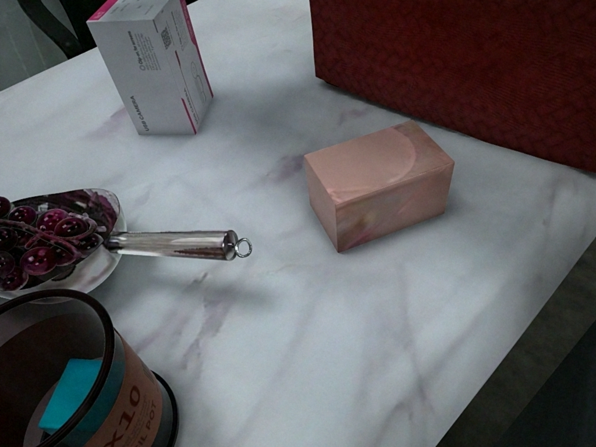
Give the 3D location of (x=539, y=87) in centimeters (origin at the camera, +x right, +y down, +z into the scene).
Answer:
(19.6, -11.1, 35.7)

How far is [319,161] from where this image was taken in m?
0.340

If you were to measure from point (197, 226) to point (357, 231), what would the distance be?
0.466 feet

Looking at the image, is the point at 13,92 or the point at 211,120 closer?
the point at 211,120

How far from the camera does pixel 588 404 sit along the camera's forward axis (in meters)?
0.323

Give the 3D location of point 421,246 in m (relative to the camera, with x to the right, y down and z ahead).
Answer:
(0.098, 0.018, 0.347)

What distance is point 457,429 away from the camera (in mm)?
918

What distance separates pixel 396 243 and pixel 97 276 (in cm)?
22.7

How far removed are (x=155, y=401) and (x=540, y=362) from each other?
39.21 inches

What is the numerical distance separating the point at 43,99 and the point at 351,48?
0.395 m

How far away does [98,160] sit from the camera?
464mm

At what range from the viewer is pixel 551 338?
1.027 m

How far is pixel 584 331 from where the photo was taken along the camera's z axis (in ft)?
3.379

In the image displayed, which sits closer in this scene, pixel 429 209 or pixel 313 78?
pixel 429 209

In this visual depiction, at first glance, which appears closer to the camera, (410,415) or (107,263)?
(410,415)

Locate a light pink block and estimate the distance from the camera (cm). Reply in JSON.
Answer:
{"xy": [378, 176], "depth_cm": 32.2}

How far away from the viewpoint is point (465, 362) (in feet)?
0.979

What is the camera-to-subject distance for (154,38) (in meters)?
0.398

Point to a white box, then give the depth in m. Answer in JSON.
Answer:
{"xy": [139, 36], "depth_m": 0.398}
